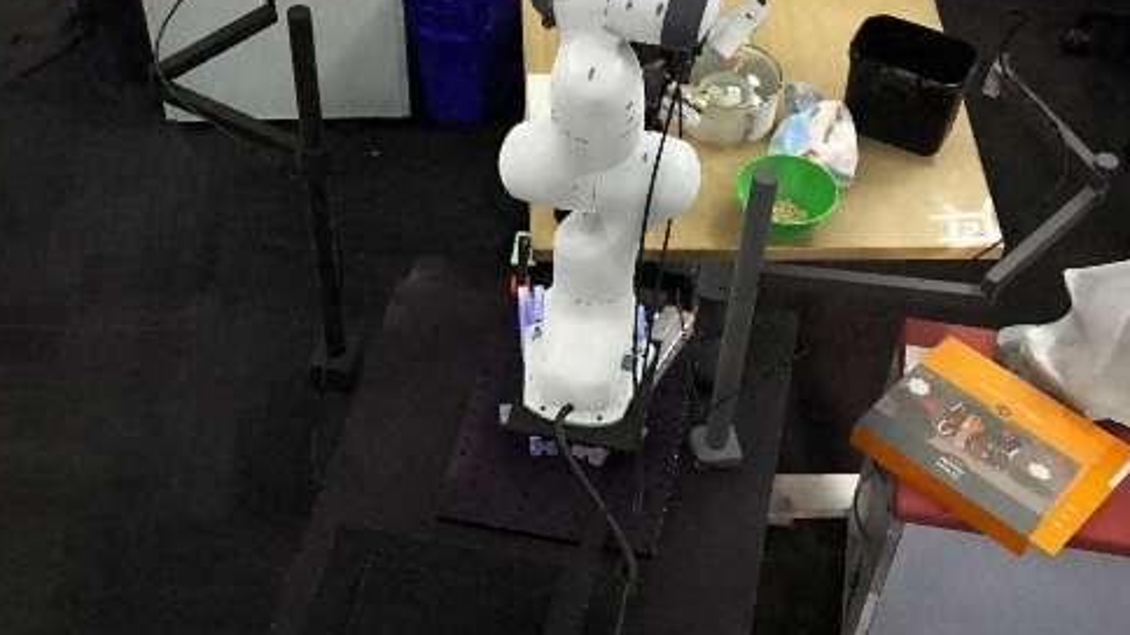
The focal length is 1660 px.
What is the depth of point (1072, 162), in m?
2.135
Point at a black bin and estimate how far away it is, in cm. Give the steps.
Pixel: (900, 106)
Edges: (883, 144), (922, 25)
Apparent size = √((922 − 883)² + (144 − 25)²) = 125 px
Real size ≈ 19.2 cm
Distance from the camera = focal length × real size / apparent size = 1660 × 19.2 / 125 = 255.0 cm
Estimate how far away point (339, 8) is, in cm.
356.6
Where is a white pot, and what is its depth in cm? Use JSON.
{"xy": [745, 122], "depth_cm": 265.4}
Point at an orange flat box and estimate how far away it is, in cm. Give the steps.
Pixel: (1042, 468)
Edges: (897, 383), (1092, 512)
Apparent size = √((1092 − 897)² + (512 − 383)²) = 234 px
Real size ≈ 35.3 cm
Distance from the camera = focal length × real size / apparent size = 1660 × 35.3 / 234 = 250.4 cm
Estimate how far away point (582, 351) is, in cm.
226.2
